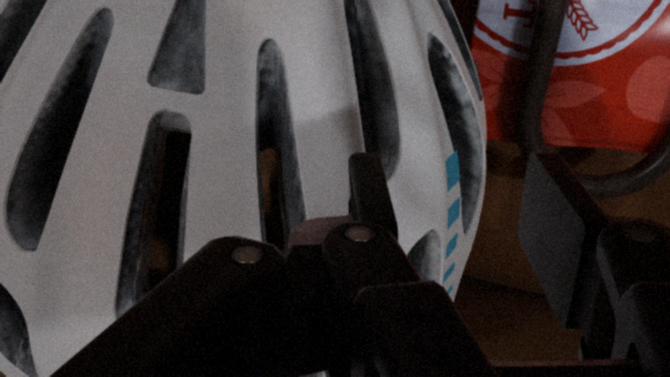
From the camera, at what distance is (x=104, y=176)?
0.748ft

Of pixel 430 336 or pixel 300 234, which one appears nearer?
pixel 430 336

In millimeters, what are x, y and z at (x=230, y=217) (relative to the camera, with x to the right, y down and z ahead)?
(-31, 9, 229)

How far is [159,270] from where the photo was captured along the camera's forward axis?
1.248 feet

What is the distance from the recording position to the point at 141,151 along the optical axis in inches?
8.83

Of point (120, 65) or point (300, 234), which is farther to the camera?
point (120, 65)

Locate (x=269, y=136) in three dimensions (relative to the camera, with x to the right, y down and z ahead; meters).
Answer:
(-0.020, -0.016, 0.232)

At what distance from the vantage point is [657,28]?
486 millimetres

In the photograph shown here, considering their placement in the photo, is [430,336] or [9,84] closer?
[430,336]

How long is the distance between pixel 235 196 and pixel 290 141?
0.023 m

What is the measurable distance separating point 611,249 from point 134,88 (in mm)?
146

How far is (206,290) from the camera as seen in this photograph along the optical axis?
0.108 m

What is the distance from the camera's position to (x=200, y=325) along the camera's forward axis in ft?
0.332

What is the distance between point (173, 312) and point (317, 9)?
137 millimetres

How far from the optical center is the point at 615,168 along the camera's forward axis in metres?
0.583

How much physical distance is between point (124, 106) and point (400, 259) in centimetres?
13.2

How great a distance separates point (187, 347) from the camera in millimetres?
98

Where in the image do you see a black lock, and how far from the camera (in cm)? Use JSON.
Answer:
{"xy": [532, 135], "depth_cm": 50.6}
